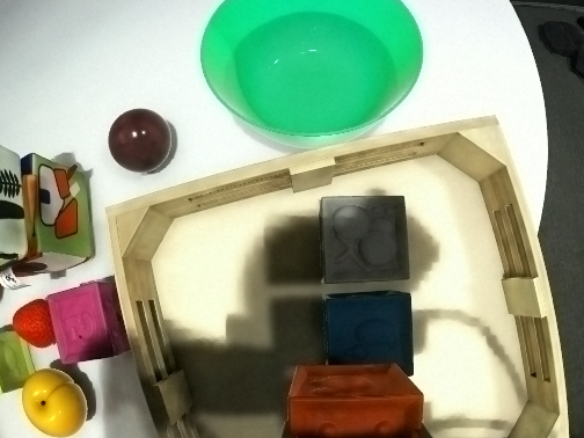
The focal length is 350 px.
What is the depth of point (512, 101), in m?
0.302
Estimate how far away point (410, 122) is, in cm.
29.3
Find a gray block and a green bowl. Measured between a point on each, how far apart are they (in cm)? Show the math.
Gray block: at (350, 238), depth ≈ 21.7 cm
Green bowl: at (325, 78), depth ≈ 29.3 cm
Gap in the image plane ≈ 14.0 cm
Depth gap = 29.3 − 21.7 = 7.6 cm
Distance = √(gap in the image plane² + depth gap²) = √(14.0² + 7.6²) = 15.9 cm
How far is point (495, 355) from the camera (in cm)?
26.2
